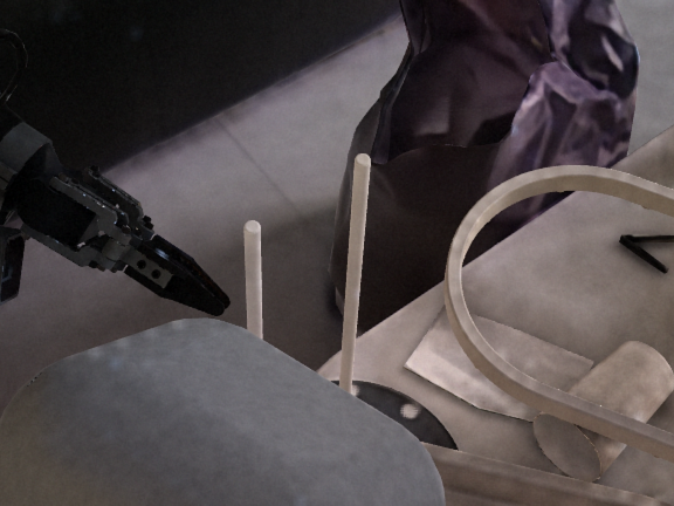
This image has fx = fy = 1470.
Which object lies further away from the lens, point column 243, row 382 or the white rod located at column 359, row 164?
white rod located at column 359, row 164

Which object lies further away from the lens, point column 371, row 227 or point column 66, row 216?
point column 371, row 227

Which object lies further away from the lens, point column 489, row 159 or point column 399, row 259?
point column 399, row 259

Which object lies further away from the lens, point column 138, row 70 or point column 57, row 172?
point column 138, row 70

